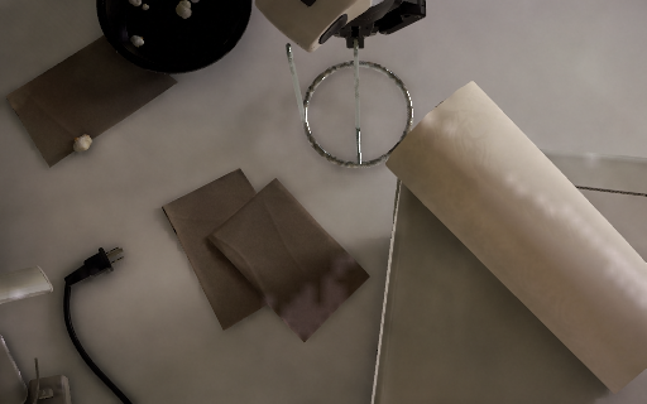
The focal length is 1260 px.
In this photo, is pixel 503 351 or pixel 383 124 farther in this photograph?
pixel 383 124

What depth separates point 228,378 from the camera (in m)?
1.43

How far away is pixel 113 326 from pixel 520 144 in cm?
57.4

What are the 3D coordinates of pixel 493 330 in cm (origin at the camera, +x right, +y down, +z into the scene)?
(15.2, 11.4, 112.0)

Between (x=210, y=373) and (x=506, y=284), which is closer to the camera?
(x=506, y=284)

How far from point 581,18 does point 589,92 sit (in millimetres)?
96

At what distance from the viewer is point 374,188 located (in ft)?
4.86

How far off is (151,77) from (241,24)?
5.25 inches

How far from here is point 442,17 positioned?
153.4cm

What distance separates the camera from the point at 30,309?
144.9 centimetres

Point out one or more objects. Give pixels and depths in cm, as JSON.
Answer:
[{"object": "brown napkin", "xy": [201, 216], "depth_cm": 147.1}, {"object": "metal wire utensil", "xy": [292, 66], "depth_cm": 125.8}, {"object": "white tissue roll", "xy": [599, 317], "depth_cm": 104.3}, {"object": "black power cord", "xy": [85, 272], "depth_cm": 144.2}]

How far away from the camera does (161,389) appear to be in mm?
1424

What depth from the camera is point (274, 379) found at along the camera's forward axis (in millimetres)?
1424

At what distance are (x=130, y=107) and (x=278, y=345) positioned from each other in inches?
13.31

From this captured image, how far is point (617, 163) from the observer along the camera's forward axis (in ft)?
3.81

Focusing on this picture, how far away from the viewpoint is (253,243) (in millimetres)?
1460

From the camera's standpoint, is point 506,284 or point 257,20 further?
point 257,20

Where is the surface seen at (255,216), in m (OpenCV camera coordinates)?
(-0.079, 0.017, 1.469)
